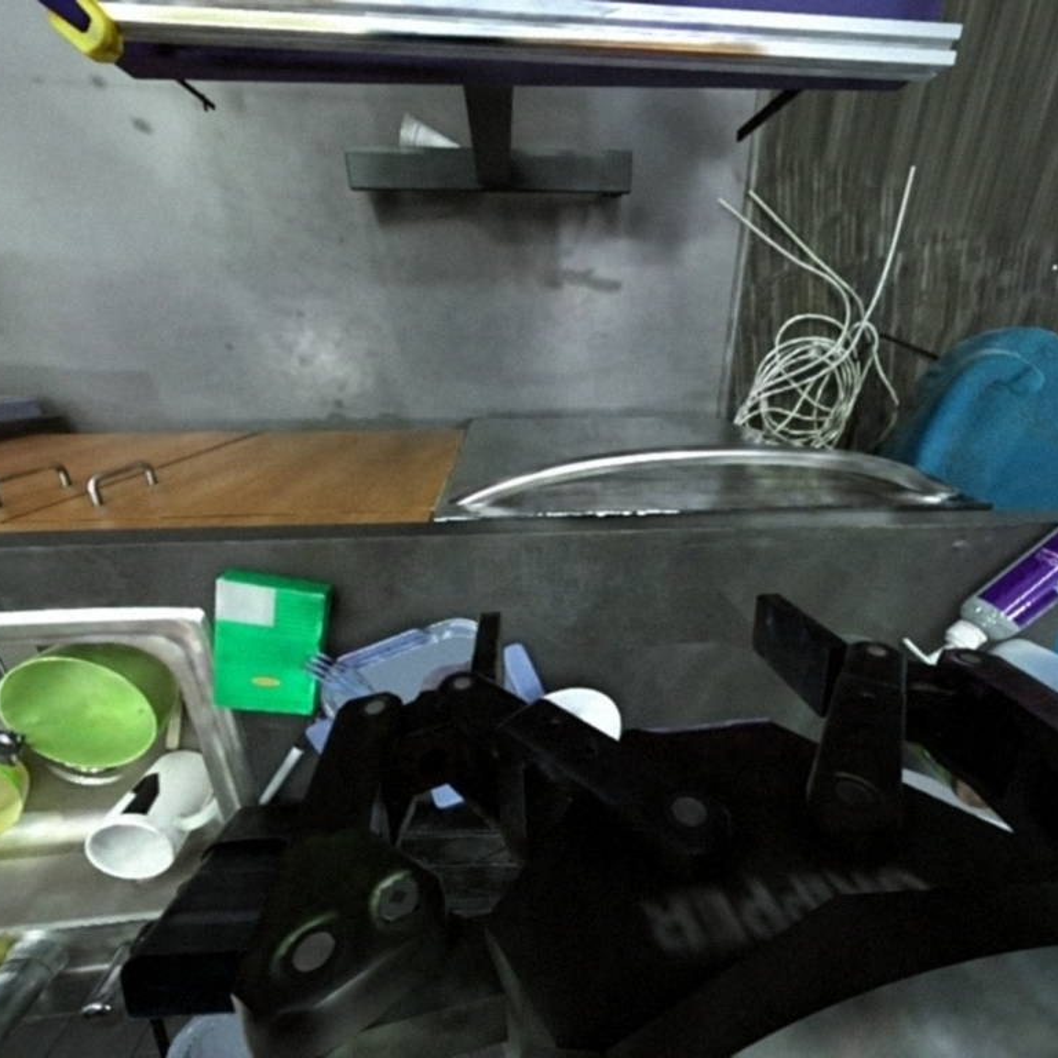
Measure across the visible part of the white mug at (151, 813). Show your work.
Real size: about 8.7 cm
Endpoints: (128, 792), (183, 843)
Apparent size = sqrt((183 - 128)^2 + (843 - 792)^2) = 75 px
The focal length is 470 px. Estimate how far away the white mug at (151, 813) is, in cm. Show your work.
Depth = focal length * real size / apparent size = 470 * 8.7 / 75 = 54.5 cm
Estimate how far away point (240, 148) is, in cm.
97.4
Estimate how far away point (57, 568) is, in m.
0.39
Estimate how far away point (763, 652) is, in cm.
15.6
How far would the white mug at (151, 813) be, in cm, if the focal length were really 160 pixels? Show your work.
Depth = focal length * real size / apparent size = 160 * 8.7 / 75 = 18.6 cm
